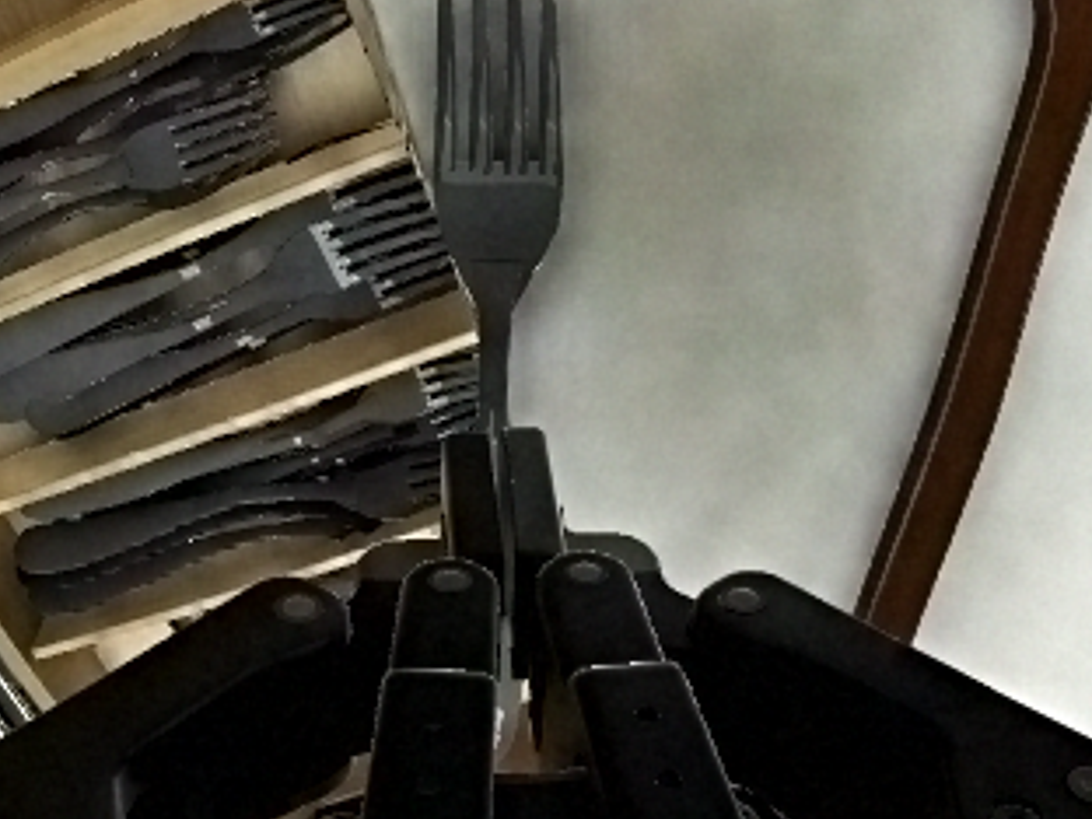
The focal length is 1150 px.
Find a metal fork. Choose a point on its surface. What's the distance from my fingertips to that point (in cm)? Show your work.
Where the fingertips would meet: pixel (494, 479), depth ≈ 18.2 cm
Metal fork: pixel (481, 204), depth ≈ 20.0 cm
Forward = object depth − fingertip depth = 20.0 − 18.2 = 1.8 cm
Right of the fingertips ≈ -0.1 cm
Down from the fingertips ≈ -4.5 cm
Distance = √(forward² + right² + down²) = √(1.8² + (-0.1)² + (-4.5)²) = 4.8 cm
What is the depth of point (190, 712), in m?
0.113
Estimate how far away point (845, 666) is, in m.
0.117
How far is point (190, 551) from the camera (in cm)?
42.3
